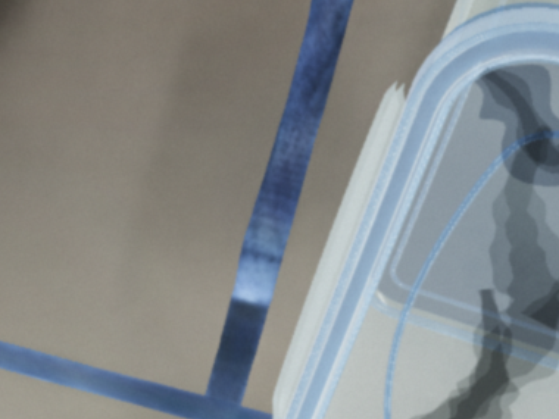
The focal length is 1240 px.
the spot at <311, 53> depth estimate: 28.6 cm.
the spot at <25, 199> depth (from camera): 32.2 cm.
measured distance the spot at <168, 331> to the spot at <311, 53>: 9.5 cm.
